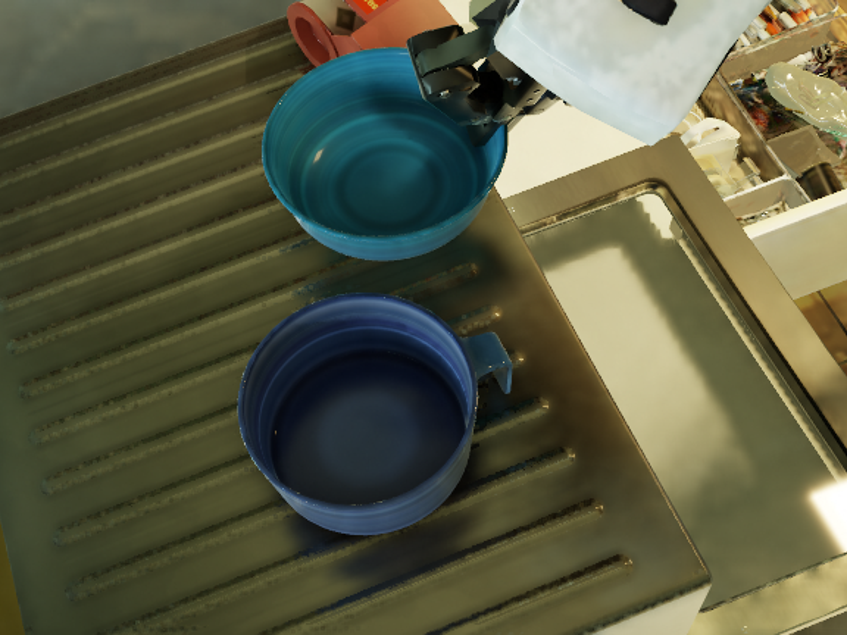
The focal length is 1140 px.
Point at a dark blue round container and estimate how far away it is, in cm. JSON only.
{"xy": [403, 404], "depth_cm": 55.4}
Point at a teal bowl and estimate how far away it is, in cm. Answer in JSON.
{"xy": [356, 109], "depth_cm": 59.4}
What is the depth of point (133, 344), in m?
0.597
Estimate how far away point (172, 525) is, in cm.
54.4
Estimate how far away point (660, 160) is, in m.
0.832
